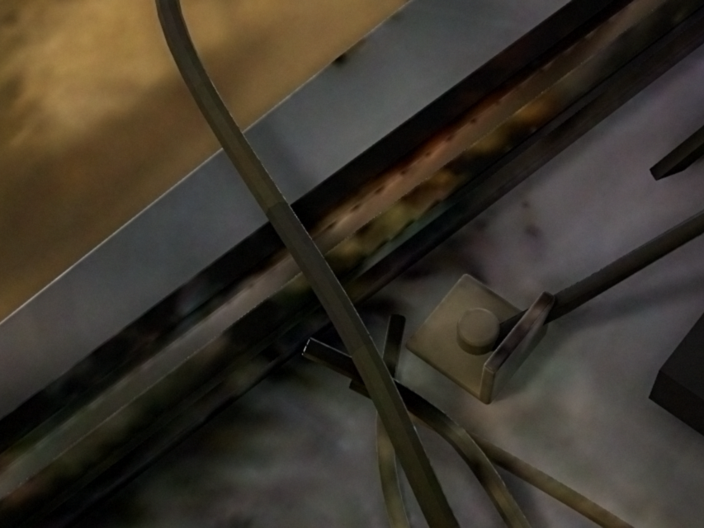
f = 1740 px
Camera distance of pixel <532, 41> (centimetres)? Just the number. 37.7
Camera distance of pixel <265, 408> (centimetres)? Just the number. 35.9
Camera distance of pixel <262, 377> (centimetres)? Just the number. 35.9
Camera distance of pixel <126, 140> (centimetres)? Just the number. 40.4
